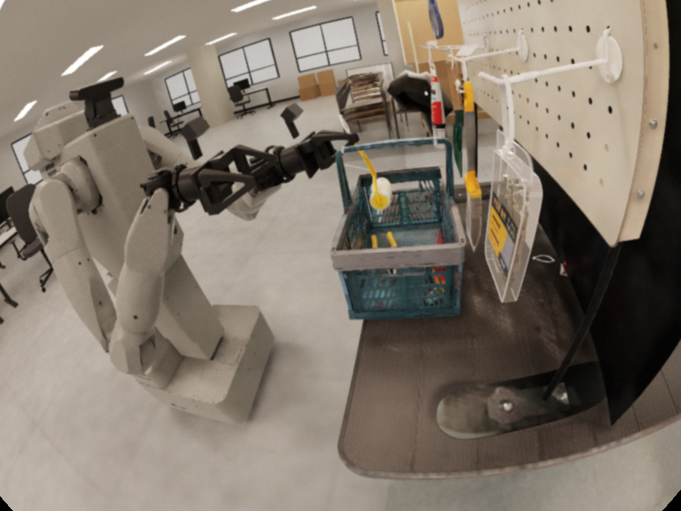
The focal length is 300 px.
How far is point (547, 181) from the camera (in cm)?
51.3
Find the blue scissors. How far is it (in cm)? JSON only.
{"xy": [434, 6], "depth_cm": 38.7}
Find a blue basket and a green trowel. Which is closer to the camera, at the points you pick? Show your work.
Blue basket: pixel (400, 300), depth ≈ 47.8 cm
Green trowel: pixel (457, 155), depth ≈ 54.2 cm
Depths: 47.8 < 54.2
Closer to the camera: blue basket
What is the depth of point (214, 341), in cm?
104.2
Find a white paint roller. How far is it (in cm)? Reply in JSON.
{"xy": [380, 199], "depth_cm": 57.2}
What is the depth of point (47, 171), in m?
0.641
